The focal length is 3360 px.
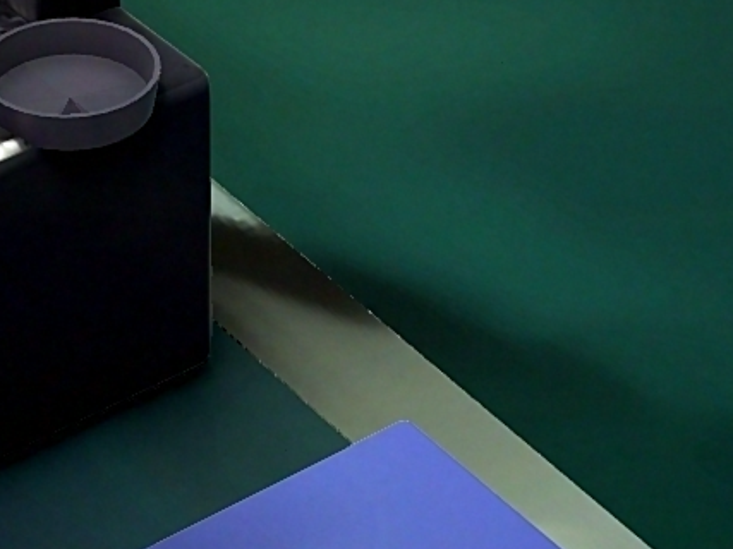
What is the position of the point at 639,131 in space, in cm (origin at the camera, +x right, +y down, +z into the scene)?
(8.6, -4.5, 106.5)

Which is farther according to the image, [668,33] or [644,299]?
[668,33]

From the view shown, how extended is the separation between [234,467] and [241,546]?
0.174 m

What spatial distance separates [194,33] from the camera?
110.4cm

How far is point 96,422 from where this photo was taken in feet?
3.072

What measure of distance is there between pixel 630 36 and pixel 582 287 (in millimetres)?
139

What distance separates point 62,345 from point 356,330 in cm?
10.0

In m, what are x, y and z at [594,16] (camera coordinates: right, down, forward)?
(0.076, -0.086, 1.118)

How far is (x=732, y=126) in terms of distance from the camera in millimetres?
1068

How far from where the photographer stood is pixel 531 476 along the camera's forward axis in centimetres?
92.2

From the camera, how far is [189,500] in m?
0.911

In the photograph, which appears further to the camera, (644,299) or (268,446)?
(644,299)

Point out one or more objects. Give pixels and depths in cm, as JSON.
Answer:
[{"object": "shallow round container", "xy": [86, 83], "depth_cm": 89.0}]

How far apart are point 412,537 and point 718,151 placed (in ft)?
1.098

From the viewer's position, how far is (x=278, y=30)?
110.7cm

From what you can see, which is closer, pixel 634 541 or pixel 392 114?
pixel 634 541

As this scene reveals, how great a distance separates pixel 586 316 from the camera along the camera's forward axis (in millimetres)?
987

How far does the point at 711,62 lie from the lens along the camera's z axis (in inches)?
43.20
